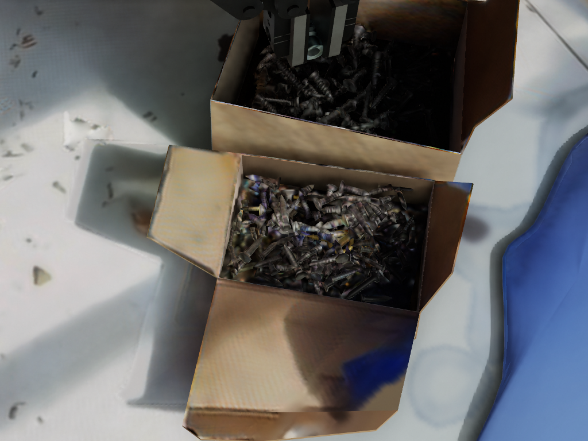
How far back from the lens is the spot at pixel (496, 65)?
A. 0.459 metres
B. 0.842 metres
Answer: A. 0.459 metres
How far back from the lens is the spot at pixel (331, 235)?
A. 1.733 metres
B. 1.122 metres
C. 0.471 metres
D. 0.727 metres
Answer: C. 0.471 metres
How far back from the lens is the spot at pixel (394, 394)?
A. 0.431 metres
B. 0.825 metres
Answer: A. 0.431 metres
